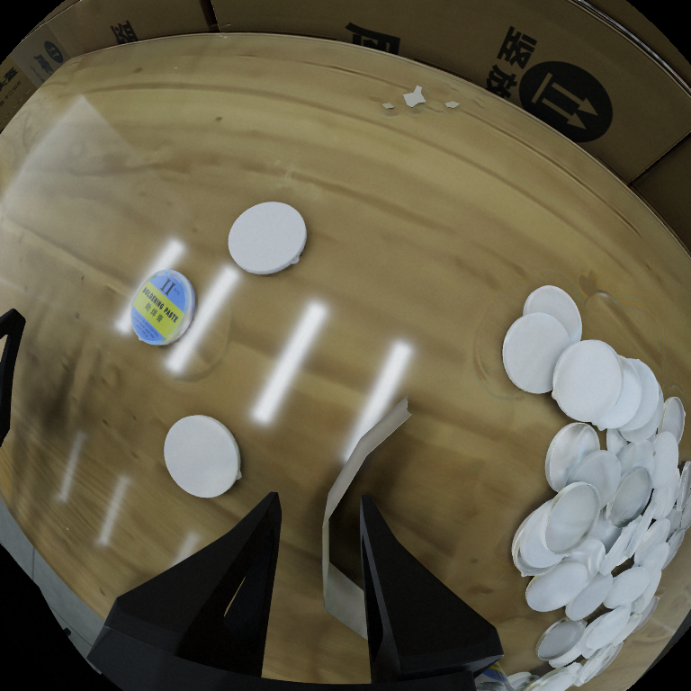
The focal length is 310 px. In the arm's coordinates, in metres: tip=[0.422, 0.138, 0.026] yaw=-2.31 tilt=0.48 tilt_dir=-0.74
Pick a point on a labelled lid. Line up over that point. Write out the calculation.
Labelled lid: at (158, 308)
Spot straight below the gripper: (329, 464)
Offset right in the picture ≈ -0.119 m
Offset up in the picture ≈ 0.099 m
Picture right, in the arm's axes = (cos(yaw), sin(yaw)) = (cos(-2.31), sin(-2.31)) = (-0.674, -0.739)
Picture up, in the arm's axes = (-sin(yaw), cos(yaw)) = (0.739, -0.674)
Move = offset right * picture right + offset up * picture up = -0.119 * (-0.674, -0.739) + 0.099 * (0.739, -0.674) = (0.153, 0.021) m
New position = tip + move = (0.422, 0.138) + (0.153, 0.021) = (0.575, 0.159) m
Distance to move = sqrt(0.153^2 + 0.021^2) = 0.154 m
Lined up already (within 0.02 m)? 0.154 >= 0.02, so no
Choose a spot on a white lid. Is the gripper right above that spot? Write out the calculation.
White lid: at (566, 534)
Spot straight below the gripper: (329, 464)
Offset right in the picture ≈ 0.165 m
Offset up in the picture ≈ -0.066 m
Picture right, in the arm's axes = (cos(yaw), sin(yaw)) = (cos(-2.31), sin(-2.31)) = (-0.674, -0.739)
Picture up, in the arm's axes = (-sin(yaw), cos(yaw)) = (0.739, -0.674)
Move = offset right * picture right + offset up * picture up = 0.165 * (-0.674, -0.739) + (-0.066) * (0.739, -0.674) = (-0.160, -0.077) m
New position = tip + move = (0.422, 0.138) + (-0.160, -0.077) = (0.262, 0.061) m
Distance to move = sqrt((-0.160)^2 + (-0.077)^2) = 0.178 m
Lined up (within 0.02 m)? 0.178 >= 0.02, so no
